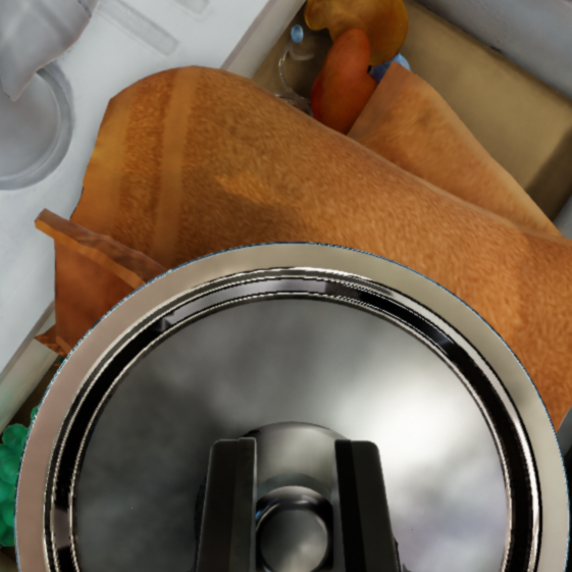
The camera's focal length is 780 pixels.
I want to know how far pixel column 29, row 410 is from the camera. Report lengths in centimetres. about 36.8 cm
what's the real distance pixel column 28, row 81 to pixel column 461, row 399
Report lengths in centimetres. about 15.8 cm
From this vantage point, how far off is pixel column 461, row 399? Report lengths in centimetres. about 14.4 cm
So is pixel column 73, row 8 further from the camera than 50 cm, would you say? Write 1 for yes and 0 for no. 0
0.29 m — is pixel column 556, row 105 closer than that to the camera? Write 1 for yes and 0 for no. 0
